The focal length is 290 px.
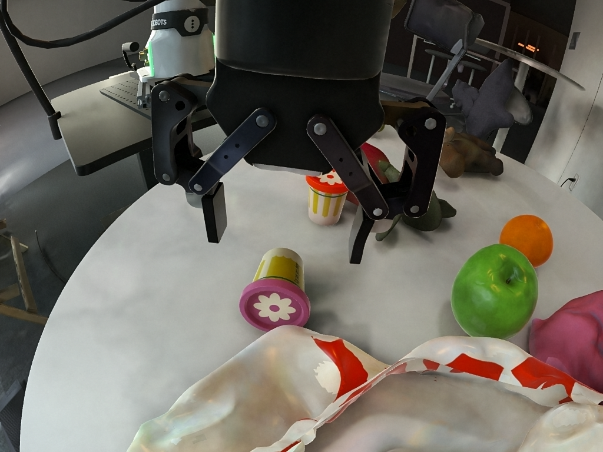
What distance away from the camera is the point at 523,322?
0.165 meters

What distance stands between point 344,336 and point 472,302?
105 mm

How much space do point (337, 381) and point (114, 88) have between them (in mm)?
820

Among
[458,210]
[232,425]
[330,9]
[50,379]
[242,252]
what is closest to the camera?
[330,9]

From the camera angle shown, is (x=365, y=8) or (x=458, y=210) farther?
(x=458, y=210)

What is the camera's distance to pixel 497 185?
0.445 meters

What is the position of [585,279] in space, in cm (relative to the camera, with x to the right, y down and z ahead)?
(42.5, 8.0, 27.7)

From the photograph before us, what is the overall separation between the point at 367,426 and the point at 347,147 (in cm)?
17.5

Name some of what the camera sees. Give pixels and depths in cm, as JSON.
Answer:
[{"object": "tall wheeled seat", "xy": [462, 30], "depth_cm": 93.0}, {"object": "green apple", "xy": [487, 282], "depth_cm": 18.0}, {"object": "brown plush toy", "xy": [459, 159], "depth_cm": 37.2}]

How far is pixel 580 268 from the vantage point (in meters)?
0.295

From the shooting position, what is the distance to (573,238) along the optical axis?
13.78 inches

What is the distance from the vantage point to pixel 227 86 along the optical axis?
116mm

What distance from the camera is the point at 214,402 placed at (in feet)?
0.448

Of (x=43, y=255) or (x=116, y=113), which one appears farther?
(x=43, y=255)

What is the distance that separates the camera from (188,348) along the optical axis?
0.652 feet

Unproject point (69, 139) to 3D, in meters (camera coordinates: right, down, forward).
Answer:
(-0.403, -0.151, 0.371)

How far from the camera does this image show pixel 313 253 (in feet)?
0.941

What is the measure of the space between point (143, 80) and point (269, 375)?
0.577 metres
